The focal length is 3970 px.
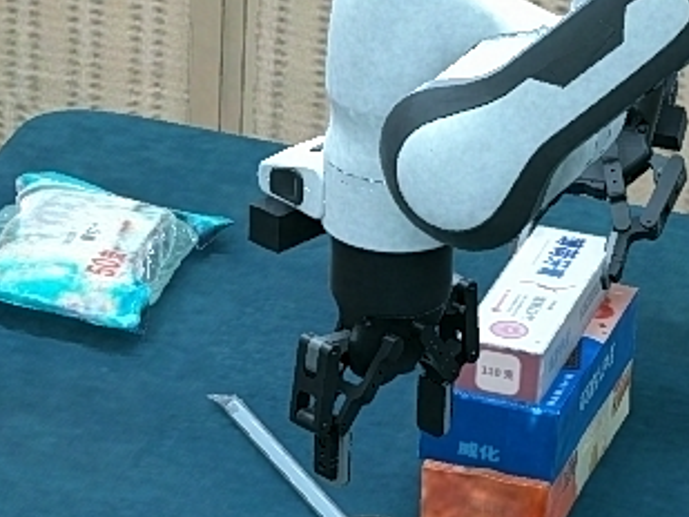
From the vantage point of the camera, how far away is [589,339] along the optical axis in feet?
9.043

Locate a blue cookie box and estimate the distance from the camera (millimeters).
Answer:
(509, 428), 2671 millimeters

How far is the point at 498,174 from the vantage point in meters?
2.207

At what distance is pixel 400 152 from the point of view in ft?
7.310

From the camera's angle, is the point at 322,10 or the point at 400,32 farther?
the point at 322,10

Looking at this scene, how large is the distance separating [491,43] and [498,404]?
17.20 inches

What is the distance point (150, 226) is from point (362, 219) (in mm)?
676

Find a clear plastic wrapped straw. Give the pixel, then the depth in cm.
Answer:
[255,431], 280.6 cm

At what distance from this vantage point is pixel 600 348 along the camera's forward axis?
9.012 ft

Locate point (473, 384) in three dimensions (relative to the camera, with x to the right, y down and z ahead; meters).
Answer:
(0.087, 0.085, 2.673)

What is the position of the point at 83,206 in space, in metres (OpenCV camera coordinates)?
(-0.199, -0.040, 3.039)

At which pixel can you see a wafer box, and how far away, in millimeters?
(536, 515), 2684 millimeters

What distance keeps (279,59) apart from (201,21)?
0.270ft

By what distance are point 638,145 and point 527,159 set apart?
24.76 inches

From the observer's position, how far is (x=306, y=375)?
94.12 inches

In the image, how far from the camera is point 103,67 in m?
3.784

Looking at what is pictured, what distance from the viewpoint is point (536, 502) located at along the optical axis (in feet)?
8.792

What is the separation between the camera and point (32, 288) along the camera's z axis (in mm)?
2950

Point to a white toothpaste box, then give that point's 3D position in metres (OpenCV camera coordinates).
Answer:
(565, 277), at (0.153, 0.013, 2.753)
